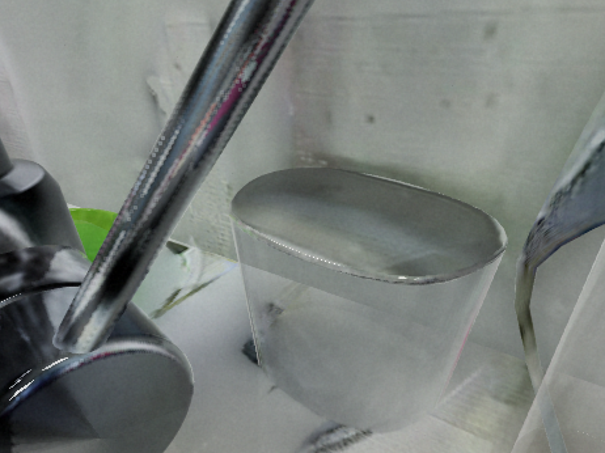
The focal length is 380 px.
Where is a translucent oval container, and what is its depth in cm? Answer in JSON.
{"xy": [339, 300], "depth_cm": 11.0}
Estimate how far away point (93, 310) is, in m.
0.06
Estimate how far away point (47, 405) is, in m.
0.06
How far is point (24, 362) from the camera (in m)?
0.06
